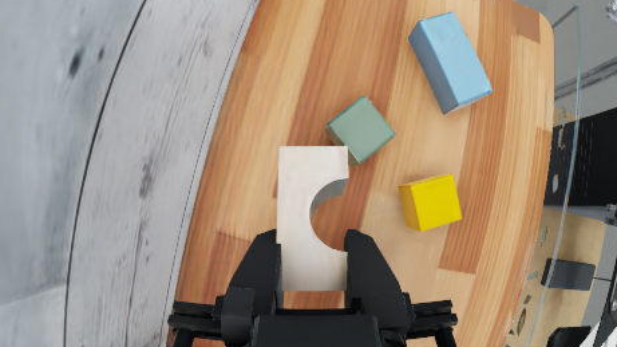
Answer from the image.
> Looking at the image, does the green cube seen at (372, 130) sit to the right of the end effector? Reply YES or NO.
YES.
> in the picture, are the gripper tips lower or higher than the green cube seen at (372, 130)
Lower.
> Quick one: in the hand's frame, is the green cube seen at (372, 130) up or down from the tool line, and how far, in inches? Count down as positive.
-1.1
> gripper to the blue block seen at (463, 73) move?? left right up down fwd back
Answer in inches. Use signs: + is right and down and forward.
[3.8, -2.3, 3.4]
